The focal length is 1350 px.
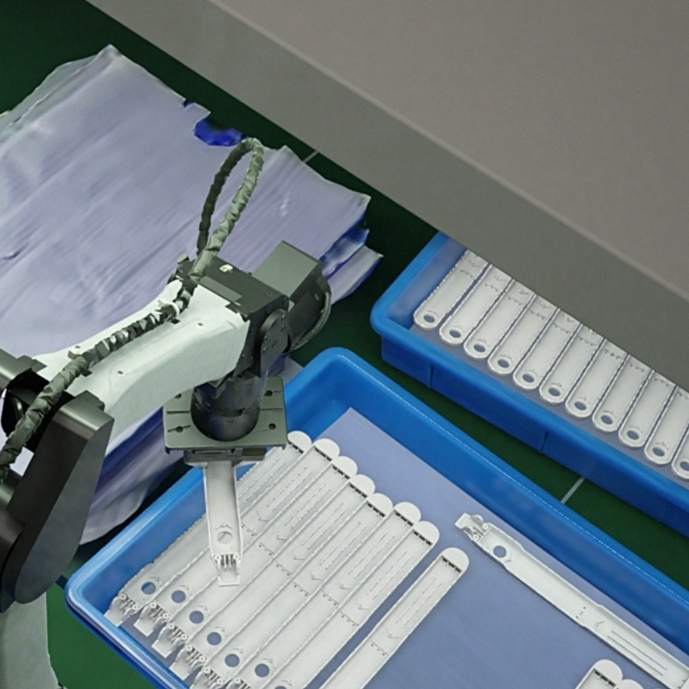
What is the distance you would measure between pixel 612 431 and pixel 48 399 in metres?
0.760

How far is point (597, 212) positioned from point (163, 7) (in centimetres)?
23.3

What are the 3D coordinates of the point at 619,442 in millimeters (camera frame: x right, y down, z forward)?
(281, 100, 1372)

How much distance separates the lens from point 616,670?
3.977 feet

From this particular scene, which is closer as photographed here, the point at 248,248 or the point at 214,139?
the point at 248,248

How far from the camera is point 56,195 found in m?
1.410

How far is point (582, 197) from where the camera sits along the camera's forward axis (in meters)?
0.558

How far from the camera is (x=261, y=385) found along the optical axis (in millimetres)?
1041

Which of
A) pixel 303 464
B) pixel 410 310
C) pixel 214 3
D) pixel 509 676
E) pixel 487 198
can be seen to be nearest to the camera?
pixel 487 198

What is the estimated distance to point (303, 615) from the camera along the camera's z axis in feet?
4.028

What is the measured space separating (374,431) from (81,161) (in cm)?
42.9

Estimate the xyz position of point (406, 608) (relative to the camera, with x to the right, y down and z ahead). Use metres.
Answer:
(0.058, 0.244, 1.242)

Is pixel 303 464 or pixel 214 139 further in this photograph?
pixel 214 139

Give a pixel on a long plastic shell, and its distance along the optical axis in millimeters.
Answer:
(217, 493), 1174 millimeters

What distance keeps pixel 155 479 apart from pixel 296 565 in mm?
155

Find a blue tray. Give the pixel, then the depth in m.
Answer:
(667, 602), 1.215 m

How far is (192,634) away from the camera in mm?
1192

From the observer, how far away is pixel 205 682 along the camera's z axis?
3.839 feet

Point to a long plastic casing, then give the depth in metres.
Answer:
(392,534), 1.286 metres

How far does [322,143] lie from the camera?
2.041ft
